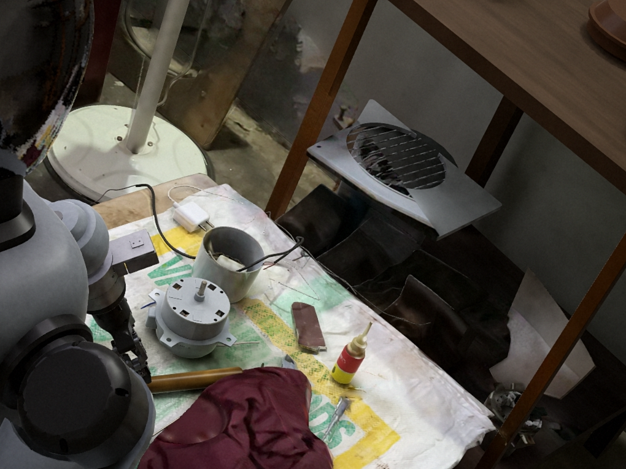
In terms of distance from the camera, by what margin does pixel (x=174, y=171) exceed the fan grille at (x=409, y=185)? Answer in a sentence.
The front-to-back separation from the fan grille at (x=409, y=185) back to pixel (x=174, y=171) is 44 centimeters.
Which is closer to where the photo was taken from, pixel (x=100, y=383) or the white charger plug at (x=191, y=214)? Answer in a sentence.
In this photo, of pixel (x=100, y=383) and the white charger plug at (x=191, y=214), the one closer to the camera is pixel (x=100, y=383).
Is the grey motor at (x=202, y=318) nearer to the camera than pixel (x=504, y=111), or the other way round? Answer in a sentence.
Out of pixel (x=504, y=111) and the grey motor at (x=202, y=318), closest to the camera is the grey motor at (x=202, y=318).
